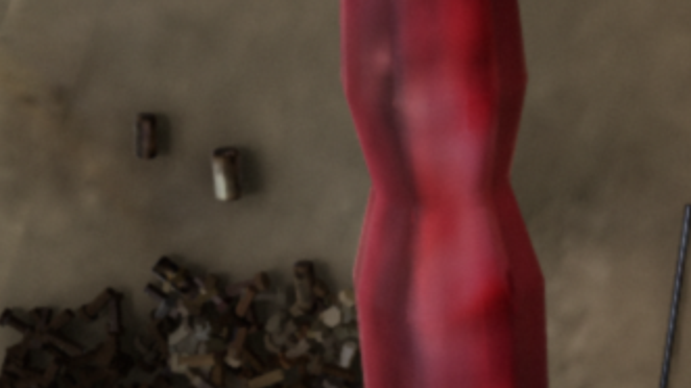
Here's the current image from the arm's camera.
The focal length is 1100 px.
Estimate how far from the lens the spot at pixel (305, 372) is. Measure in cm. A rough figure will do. 31 centimetres
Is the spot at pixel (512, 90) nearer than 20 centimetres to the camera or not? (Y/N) Y
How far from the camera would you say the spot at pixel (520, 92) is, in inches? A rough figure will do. 5 inches
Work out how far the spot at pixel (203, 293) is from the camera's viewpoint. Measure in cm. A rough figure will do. 31 centimetres
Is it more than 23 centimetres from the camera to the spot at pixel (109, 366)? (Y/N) Y
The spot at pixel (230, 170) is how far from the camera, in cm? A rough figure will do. 30 centimetres
